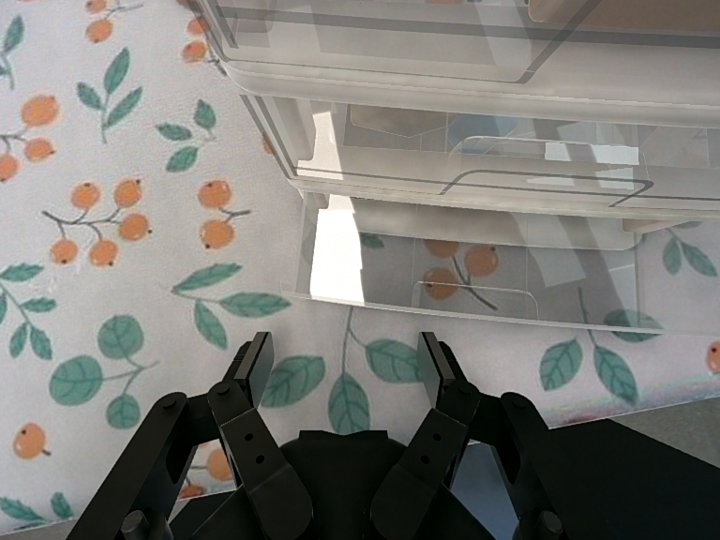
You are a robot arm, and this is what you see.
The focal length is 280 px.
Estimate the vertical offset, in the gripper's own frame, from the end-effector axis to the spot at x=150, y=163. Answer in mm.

Up by 92 millimetres.

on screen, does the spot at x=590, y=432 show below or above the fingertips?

Below.

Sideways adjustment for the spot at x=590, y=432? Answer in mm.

Right by 330 millimetres.

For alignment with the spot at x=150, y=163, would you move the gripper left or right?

Left.

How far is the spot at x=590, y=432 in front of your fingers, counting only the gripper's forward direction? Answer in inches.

About 5.1 inches.

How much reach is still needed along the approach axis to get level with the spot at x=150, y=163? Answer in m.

About 0.087 metres.

